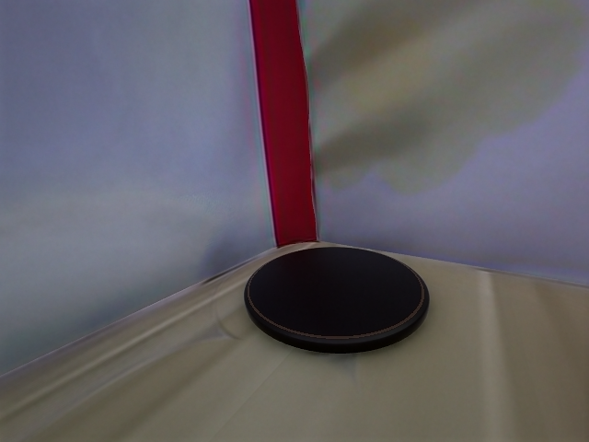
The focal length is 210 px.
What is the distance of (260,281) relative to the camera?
0.455 ft

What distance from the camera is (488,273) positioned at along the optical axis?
0.137m

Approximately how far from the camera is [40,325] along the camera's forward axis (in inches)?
3.98

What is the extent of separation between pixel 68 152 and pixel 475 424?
0.155m

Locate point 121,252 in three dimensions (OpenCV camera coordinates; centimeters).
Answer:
(-8.9, 1.6, 10.8)

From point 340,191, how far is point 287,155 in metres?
0.058

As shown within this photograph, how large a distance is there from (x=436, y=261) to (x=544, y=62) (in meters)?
0.126

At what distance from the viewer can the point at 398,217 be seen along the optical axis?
0.559 ft

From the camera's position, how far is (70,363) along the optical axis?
0.095 meters

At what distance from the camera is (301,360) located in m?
0.086

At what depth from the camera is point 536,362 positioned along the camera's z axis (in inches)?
3.03

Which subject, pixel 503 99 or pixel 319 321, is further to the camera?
pixel 503 99

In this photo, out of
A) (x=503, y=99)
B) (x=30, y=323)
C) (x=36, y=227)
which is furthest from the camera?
(x=503, y=99)

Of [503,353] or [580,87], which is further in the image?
[580,87]

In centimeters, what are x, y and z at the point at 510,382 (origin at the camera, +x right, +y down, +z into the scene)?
(7.2, 5.4, 7.1)

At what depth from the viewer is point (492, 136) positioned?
0.419 feet

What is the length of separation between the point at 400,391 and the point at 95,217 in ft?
0.423

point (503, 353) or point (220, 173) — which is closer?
point (503, 353)

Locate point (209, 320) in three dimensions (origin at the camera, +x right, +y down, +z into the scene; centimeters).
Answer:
(-4.6, 5.4, 11.5)

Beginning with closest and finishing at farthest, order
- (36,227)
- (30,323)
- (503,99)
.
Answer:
(36,227) < (30,323) < (503,99)

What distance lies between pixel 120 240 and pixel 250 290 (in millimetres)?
71

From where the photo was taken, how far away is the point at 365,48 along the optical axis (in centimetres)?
15.3

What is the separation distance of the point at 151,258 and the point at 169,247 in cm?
1.1
